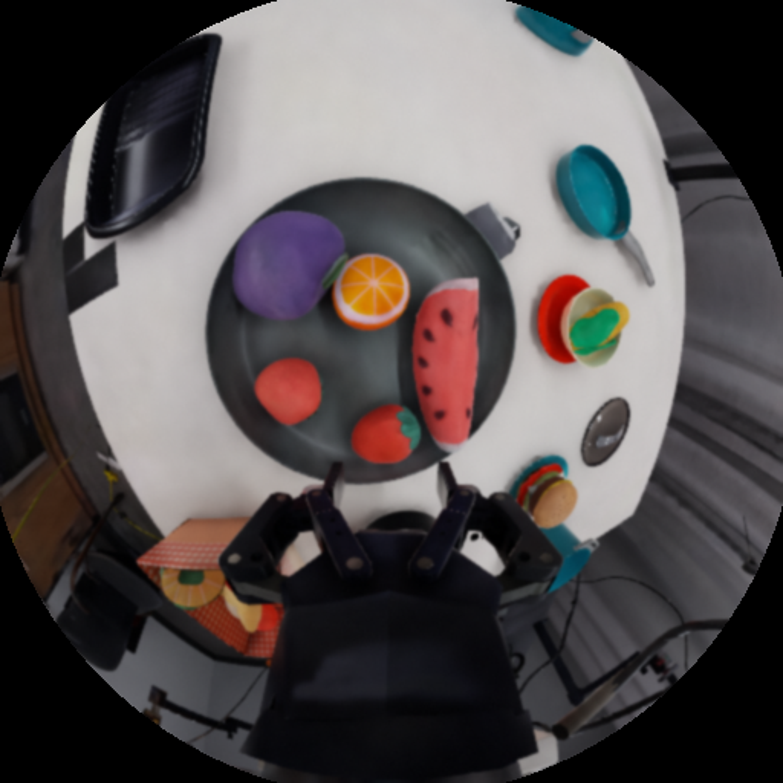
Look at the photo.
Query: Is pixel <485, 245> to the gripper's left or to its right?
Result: right
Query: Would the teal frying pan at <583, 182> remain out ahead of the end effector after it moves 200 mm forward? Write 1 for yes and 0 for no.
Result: 0
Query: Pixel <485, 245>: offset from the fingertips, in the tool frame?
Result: right 73 mm / up 164 mm / forward 38 mm
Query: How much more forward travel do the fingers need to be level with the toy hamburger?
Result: 65 mm
